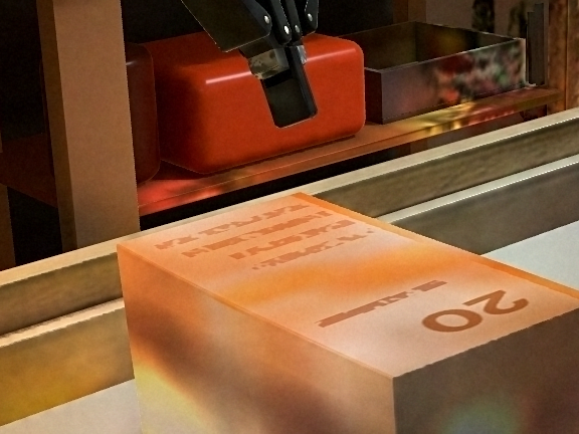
Query: Depth estimate for the crate near (395, 86), please. I need it in m.
Result: 2.41
Query: Estimate depth: the point at (6, 205). I need it in m.
Result: 2.39
Query: Verify: the point at (90, 189) has smaller depth from the camera than the point at (560, 90). Answer yes or no.
Result: Yes
Query: I want the one farther from the camera, the point at (393, 390) or the point at (170, 198).
Result: point at (170, 198)
Query: Based on this photo, what's the distance between the point at (26, 239) and the point at (560, 90)? I need it in m.
Result: 1.01
Query: Estimate depth: the point at (26, 239). I need it in m.
Result: 2.60
Query: depth from camera for the point at (336, 149)
I need it in m.
Result: 2.29
